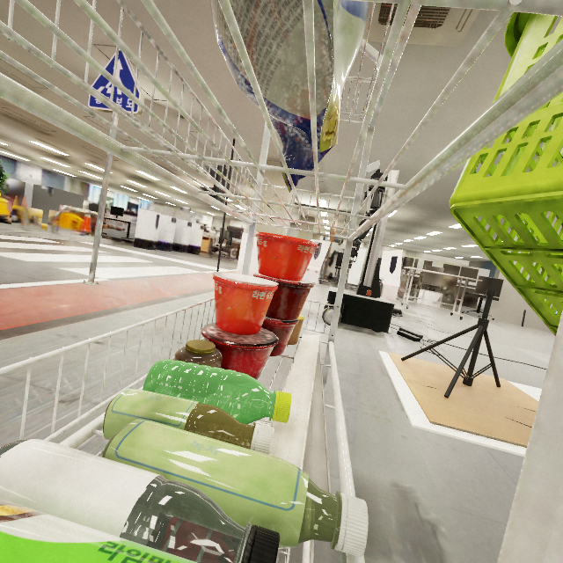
The surface at [545, 266] sits 205 millimetres from the camera.
The black tripod stand @ [467, 377] is at a depth of 1669 millimetres.
Of the surface at [69, 125] and the snack rack @ [550, 84], the one with the larger depth is the surface at [69, 125].
From the lens, the surface at [31, 348] is about 1192 millimetres away.
From the lens, the surface at [239, 23] is about 192 millimetres away.
As the crow flies, the snack rack @ [550, 84] to the black tripod stand @ [467, 377] is 1961 millimetres.
The picture puts the surface at [305, 127] at a depth of 266 millimetres.
From the viewpoint of this photo, the surface at [119, 412] is 257 millimetres away.
